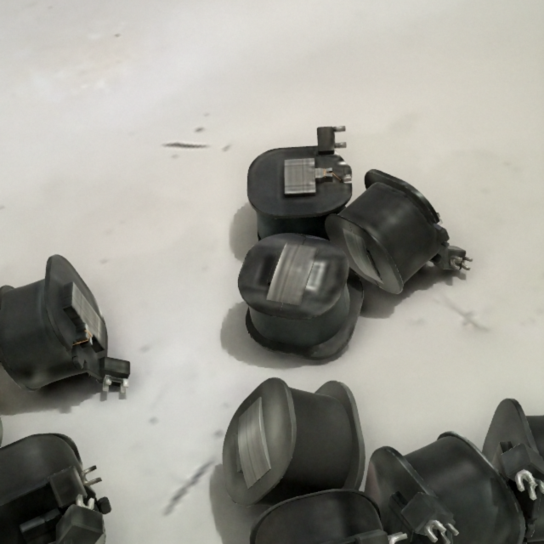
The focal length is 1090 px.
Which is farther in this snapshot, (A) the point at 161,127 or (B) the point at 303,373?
(A) the point at 161,127

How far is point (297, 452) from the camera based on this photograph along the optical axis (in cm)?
25.0

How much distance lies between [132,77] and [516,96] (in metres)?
0.147

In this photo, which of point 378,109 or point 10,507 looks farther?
point 378,109

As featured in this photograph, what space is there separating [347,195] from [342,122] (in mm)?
70

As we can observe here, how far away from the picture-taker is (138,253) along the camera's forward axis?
1.152 feet

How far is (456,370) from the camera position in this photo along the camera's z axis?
1.003 ft

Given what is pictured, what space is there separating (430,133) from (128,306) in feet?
0.416

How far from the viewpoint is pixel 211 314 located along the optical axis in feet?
1.079

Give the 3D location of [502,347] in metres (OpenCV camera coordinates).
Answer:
(0.066, 0.021, 0.310)

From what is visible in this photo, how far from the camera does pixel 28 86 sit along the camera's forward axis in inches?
16.78

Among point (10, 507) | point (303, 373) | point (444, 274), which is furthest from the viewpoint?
point (444, 274)

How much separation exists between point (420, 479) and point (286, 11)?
0.264 meters

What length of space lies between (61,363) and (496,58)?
0.704 feet

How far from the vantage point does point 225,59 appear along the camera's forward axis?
0.429m

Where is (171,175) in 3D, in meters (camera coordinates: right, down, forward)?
(-0.035, -0.034, 0.379)

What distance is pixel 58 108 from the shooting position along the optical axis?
0.414 meters

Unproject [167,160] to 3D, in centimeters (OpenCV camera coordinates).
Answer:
(-3.7, -3.9, 38.5)

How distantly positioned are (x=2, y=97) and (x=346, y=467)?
234 mm

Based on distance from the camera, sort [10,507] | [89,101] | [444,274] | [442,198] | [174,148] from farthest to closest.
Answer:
[89,101] → [174,148] → [442,198] → [444,274] → [10,507]

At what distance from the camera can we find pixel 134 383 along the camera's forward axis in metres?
0.311

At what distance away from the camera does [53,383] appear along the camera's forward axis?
31.4 cm

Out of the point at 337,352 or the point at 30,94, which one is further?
the point at 30,94
